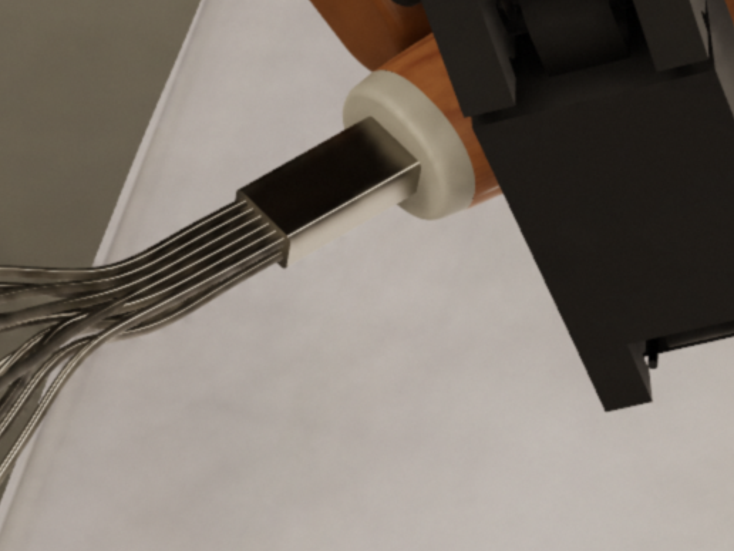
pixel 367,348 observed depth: 594 mm
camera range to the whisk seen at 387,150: 489 mm
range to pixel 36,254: 1483 mm
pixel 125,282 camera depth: 472 mm
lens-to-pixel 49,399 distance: 463 mm
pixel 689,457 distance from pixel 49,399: 138 mm
